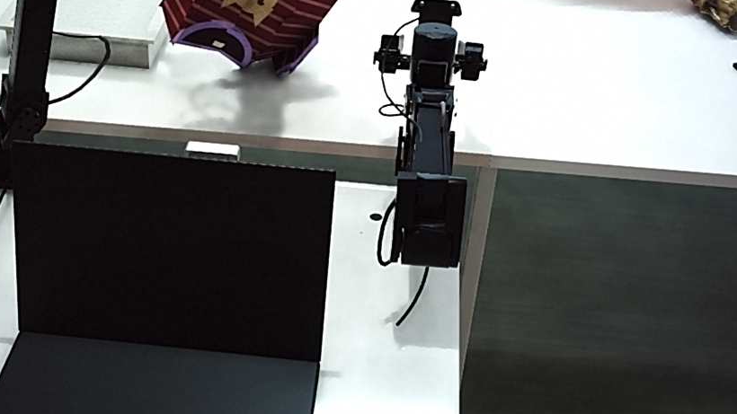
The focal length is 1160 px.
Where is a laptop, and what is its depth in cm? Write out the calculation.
Position in the image: (229, 332)
Edges: (18, 318), (321, 353)
Span in the image = √((321 - 18)² + (353 - 318)²) = 305 px
Actual span ≈ 37.9 cm
Distance from the camera = focal length × actual span / span in the image = 1160 × 37.9 / 305 = 144.1 cm
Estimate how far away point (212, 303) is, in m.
1.405
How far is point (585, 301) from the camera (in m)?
2.749
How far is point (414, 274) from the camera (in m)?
1.600
